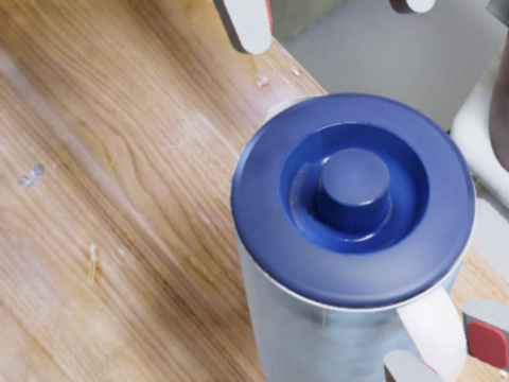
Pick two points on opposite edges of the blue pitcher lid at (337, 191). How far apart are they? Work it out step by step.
Real span ~ 15.8 cm
Opposite edges: (245, 146), (460, 253)
Span in pixels = sqrt((460 - 245)**2 + (253 - 146)**2) = 240 px
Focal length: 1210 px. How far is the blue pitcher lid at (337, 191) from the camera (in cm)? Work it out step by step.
Distance = focal length * real span / span in pixels = 1210 * 15.8 / 240 = 79.7 cm
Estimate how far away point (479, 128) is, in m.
1.35
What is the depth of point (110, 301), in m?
1.03
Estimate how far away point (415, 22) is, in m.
2.29
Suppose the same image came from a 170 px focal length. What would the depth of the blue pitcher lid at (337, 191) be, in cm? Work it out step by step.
Distance = focal length * real span / span in pixels = 170 * 15.8 / 240 = 11.2 cm
